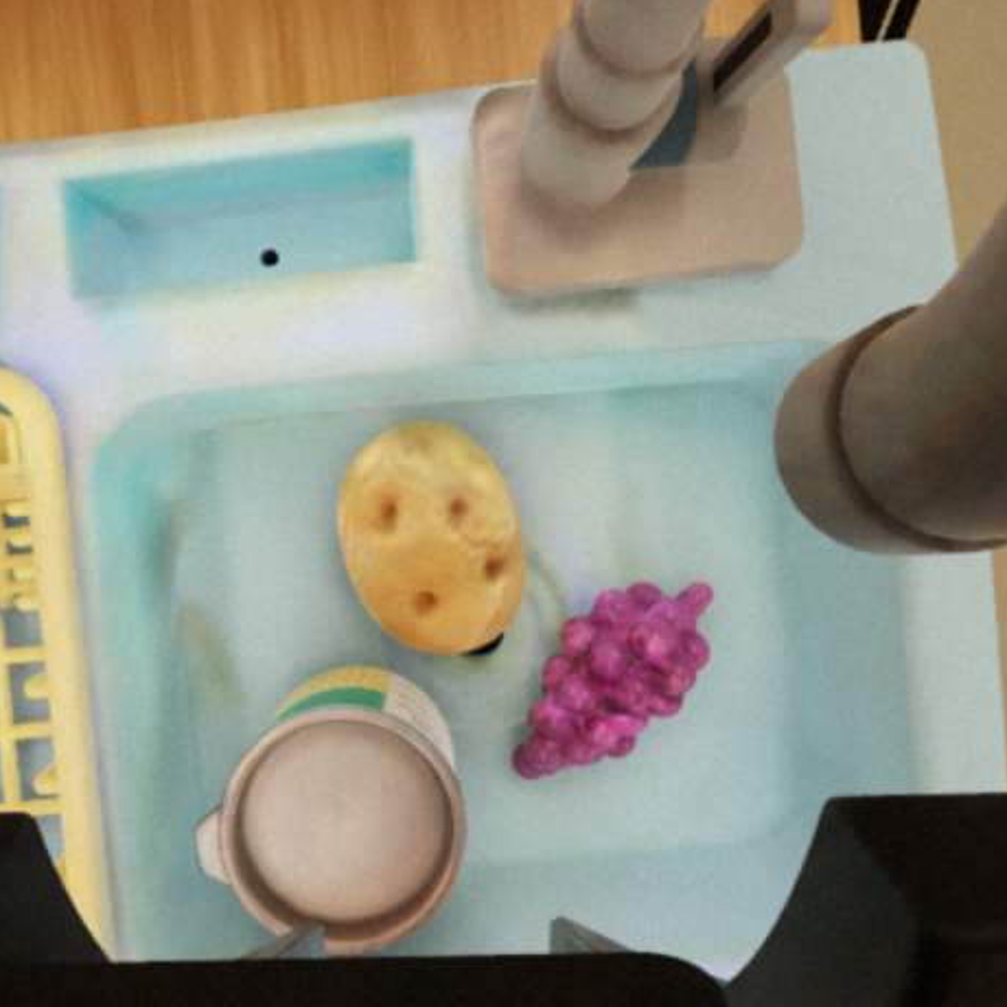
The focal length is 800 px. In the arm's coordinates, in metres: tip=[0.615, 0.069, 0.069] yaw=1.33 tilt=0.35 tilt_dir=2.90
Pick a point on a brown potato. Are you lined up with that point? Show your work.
Brown potato: pixel (438, 548)
Where the gripper would land: (433, 787)
Gap right in the image ≈ 0.003 m
Gap up in the image ≈ 0.064 m
Image right, in the arm's axes = (cos(yaw), sin(yaw)) = (cos(1.33), sin(1.33)) = (0.238, 0.971)
Image up, in the arm's axes = (-sin(yaw), cos(yaw)) = (-0.971, 0.238)
Move = gap right × image right + gap up × image up = 0.003 × (0.238, 0.971) + 0.064 × (-0.971, 0.238) = (-0.061, 0.018) m
Goal = tip + move = (0.615, 0.069) + (-0.061, 0.018) = (0.554, 0.087) m
Distance to move = √((-0.061)² + 0.018²) = 0.064 m
Lined up (within 0.02 m)? 0.064 ≥ 0.02, so no
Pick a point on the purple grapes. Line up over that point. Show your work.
Purple grapes: pixel (616, 681)
Where the gripper would land: (433, 787)
Gap right in the image ≈ 0.054 m
Gap up in the image ≈ 0.025 m
Image right, in the arm's axes = (cos(yaw), sin(yaw)) = (cos(1.33), sin(1.33)) = (0.238, 0.971)
Image up, in the arm's axes = (-sin(yaw), cos(yaw)) = (-0.971, 0.238)
Move = gap right × image right + gap up × image up = 0.054 × (0.238, 0.971) + 0.025 × (-0.971, 0.238) = (-0.011, 0.058) m
Goal = tip + move = (0.615, 0.069) + (-0.011, 0.058) = (0.604, 0.127) m
Distance to move = √((-0.011)² + 0.058²) = 0.059 m
Lined up already (within 0.02 m)? 0.059 ≥ 0.02, so no
